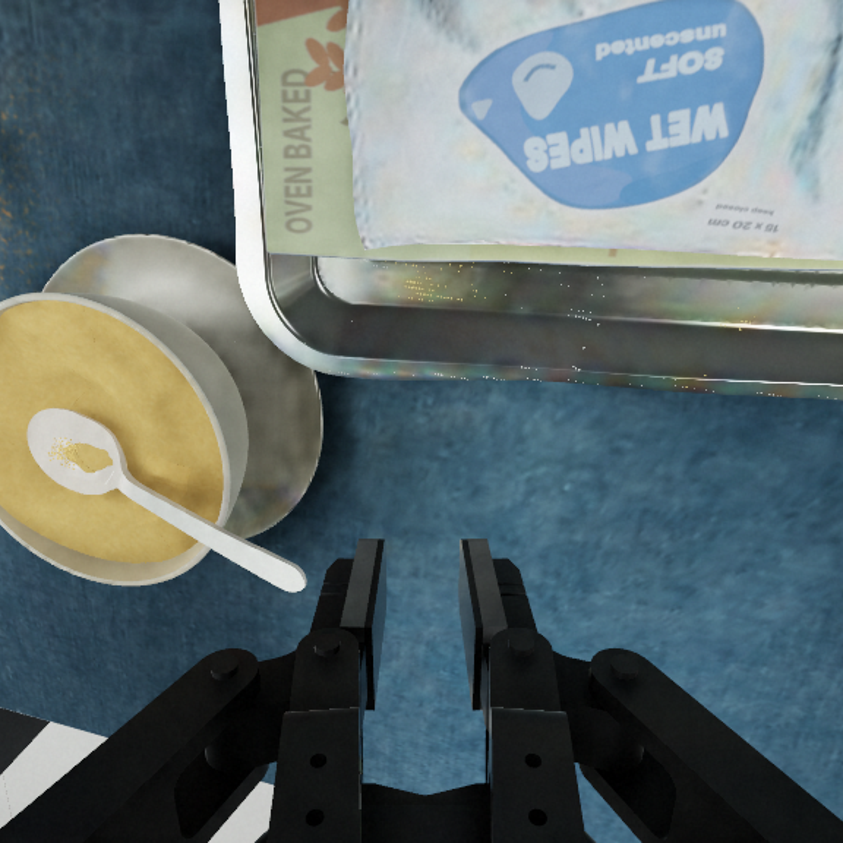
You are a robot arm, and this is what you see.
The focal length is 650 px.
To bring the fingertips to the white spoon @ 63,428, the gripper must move 14 cm to the left, 0 cm up and 10 cm forward.
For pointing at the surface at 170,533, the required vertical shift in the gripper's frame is down.
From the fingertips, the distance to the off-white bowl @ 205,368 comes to 12 cm.
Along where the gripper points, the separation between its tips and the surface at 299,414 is 12 cm.
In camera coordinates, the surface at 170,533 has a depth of 26 cm.
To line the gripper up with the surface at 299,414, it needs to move 5 cm to the left.
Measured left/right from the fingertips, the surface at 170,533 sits 10 cm to the left.
